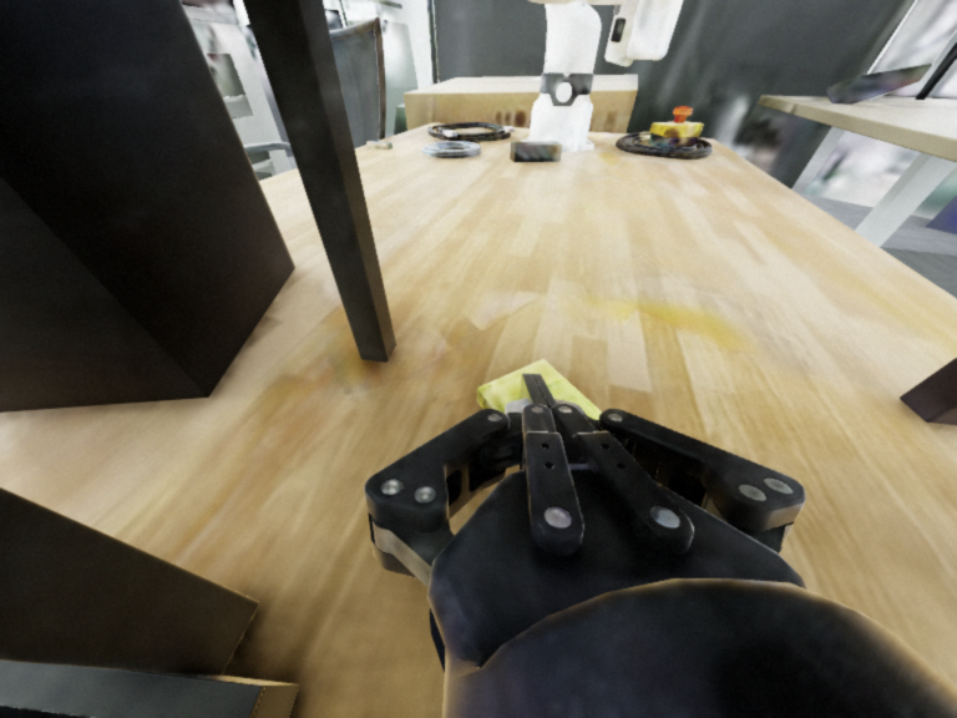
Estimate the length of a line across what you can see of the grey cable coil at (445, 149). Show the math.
Real size ≈ 13.5 cm
Endpoints: (421, 149), (480, 149)
Size in pixels = 480 - 421 = 59 px
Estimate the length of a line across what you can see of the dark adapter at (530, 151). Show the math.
Real size ≈ 11.1 cm
Endpoints: (509, 152), (561, 150)
Size in pixels = √((561 - 509)² + (152 - 150)²) = 52 px
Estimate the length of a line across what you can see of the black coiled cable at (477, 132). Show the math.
Real size ≈ 23.4 cm
Endpoints: (427, 132), (510, 132)
Size in pixels = 510 - 427 = 83 px
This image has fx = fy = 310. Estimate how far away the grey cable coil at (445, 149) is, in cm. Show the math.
Depth = focal length · real size / size in pixels = 310 · 13.5 / 59 = 70.9 cm
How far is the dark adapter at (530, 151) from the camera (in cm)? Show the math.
Depth = focal length · real size / size in pixels = 310 · 11.1 / 52 = 66.2 cm
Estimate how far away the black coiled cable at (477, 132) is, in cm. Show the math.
Depth = focal length · real size / size in pixels = 310 · 23.4 / 83 = 87.4 cm
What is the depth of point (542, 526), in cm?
6.9
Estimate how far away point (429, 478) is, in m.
0.089
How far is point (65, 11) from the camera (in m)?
0.129
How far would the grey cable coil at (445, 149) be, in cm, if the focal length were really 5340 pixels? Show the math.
Depth = focal length · real size / size in pixels = 5340 · 13.5 / 59 = 1221.9 cm
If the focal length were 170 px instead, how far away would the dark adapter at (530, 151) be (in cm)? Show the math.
Depth = focal length · real size / size in pixels = 170 · 11.1 / 52 = 36.3 cm
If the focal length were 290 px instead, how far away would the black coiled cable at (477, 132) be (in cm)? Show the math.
Depth = focal length · real size / size in pixels = 290 · 23.4 / 83 = 81.8 cm
